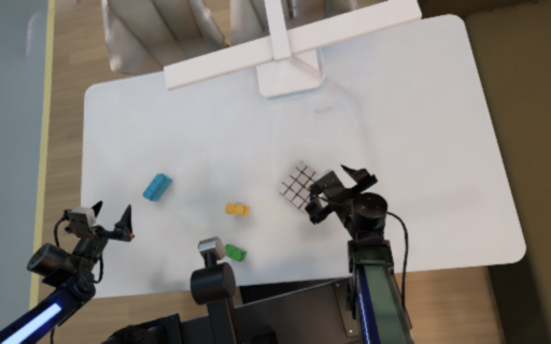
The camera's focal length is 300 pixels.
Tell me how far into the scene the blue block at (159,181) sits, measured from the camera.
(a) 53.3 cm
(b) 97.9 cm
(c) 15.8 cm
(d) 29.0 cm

(b) 97.9 cm

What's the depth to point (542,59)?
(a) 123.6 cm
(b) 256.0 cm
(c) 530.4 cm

(a) 123.6 cm

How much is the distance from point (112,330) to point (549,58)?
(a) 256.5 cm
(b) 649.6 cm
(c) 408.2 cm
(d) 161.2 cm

(a) 256.5 cm

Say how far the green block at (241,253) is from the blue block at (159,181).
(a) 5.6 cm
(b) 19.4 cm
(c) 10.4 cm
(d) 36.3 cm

(d) 36.3 cm

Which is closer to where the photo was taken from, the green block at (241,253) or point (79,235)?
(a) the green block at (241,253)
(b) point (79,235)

(b) point (79,235)

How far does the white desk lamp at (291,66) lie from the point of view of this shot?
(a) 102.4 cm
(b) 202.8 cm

(a) 102.4 cm

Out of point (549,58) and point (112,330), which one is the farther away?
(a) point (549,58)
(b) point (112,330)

(b) point (112,330)

